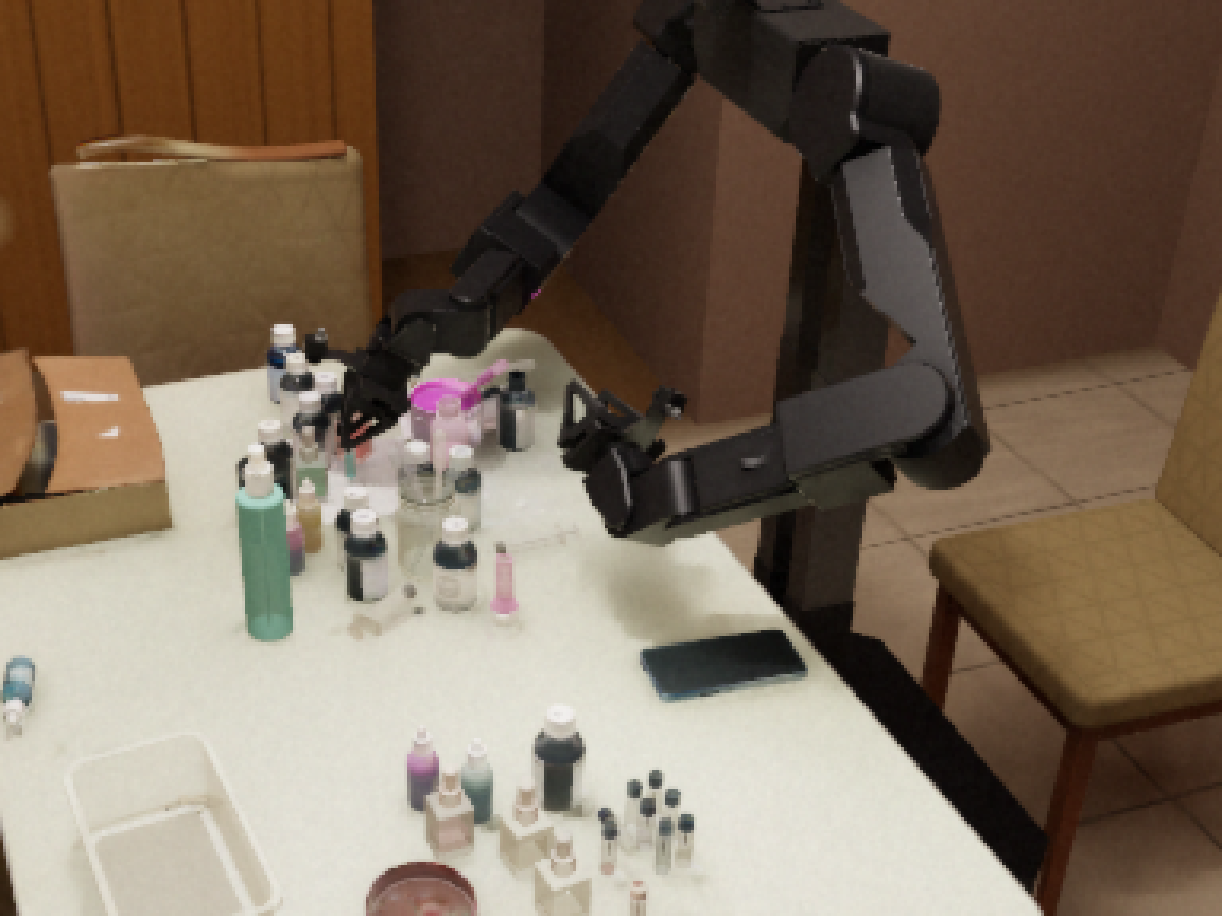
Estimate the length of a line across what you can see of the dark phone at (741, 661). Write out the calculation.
True size ≈ 16.5 cm
Opposite edges: (647, 677), (798, 652)
Apparent size = √((798 - 647)² + (677 - 652)²) = 153 px
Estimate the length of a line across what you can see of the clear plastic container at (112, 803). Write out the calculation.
True size ≈ 13.6 cm
Opposite edges: (89, 865), (244, 813)
Apparent size = √((244 - 89)² + (865 - 813)²) = 163 px
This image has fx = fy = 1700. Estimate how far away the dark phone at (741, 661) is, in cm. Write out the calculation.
Distance = focal length × true size / apparent size = 1700 × 16.5 / 153 = 183.3 cm
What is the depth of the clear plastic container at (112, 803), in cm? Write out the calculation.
Distance = focal length × true size / apparent size = 1700 × 13.6 / 163 = 141.8 cm
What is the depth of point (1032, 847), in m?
2.390
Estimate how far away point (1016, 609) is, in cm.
252.7
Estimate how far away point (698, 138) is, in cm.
363.5
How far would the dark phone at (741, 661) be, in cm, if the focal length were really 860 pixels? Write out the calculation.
Distance = focal length × true size / apparent size = 860 × 16.5 / 153 = 92.7 cm
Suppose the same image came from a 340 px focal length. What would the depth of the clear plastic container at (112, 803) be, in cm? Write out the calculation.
Distance = focal length × true size / apparent size = 340 × 13.6 / 163 = 28.4 cm
